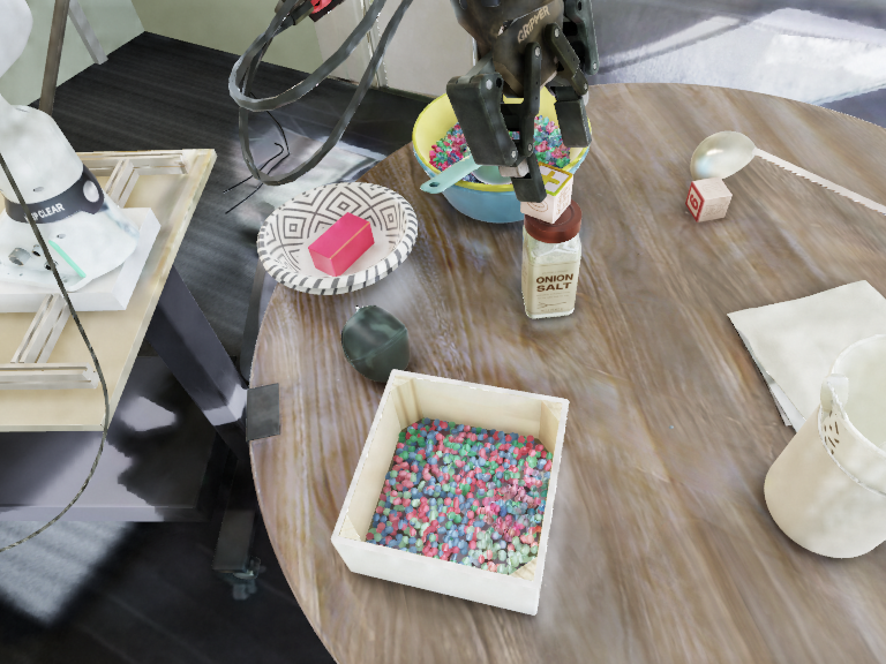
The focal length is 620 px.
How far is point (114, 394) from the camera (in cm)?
89.9
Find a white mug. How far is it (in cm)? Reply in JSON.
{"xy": [840, 513], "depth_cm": 37.4}
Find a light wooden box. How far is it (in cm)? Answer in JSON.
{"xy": [524, 589], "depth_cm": 36.9}
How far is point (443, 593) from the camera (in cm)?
42.1
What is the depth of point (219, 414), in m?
1.340
